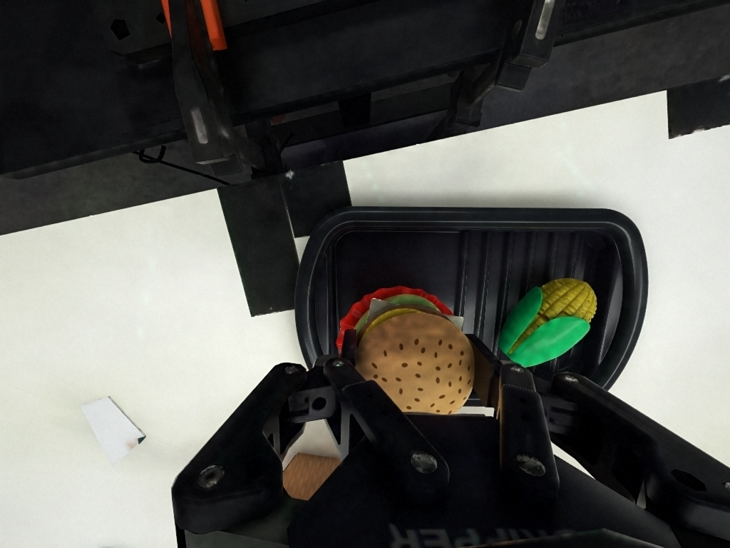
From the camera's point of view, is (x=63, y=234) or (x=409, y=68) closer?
(x=409, y=68)

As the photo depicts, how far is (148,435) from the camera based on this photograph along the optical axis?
259 mm

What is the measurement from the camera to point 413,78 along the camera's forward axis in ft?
0.644

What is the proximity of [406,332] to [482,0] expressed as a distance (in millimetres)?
210

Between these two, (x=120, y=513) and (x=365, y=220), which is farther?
(x=120, y=513)

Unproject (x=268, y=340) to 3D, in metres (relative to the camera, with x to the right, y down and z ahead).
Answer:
(-0.083, 0.057, 0.241)

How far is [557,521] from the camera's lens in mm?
60

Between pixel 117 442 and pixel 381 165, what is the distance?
0.341 m

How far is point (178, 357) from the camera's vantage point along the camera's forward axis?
0.800ft

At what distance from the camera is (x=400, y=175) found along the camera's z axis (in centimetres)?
21.5

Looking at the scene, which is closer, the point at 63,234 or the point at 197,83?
the point at 197,83

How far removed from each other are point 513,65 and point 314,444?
322mm

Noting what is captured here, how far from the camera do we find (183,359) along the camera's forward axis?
0.244 metres

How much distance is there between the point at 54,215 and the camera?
984 millimetres

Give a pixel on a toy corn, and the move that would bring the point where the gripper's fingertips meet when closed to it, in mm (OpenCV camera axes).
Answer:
[530,330], offset (92, -1, 31)

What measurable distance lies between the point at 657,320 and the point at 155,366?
43.4 centimetres

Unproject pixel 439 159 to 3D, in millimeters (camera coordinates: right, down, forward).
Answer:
(56, -87, 212)

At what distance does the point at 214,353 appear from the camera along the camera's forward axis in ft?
0.798
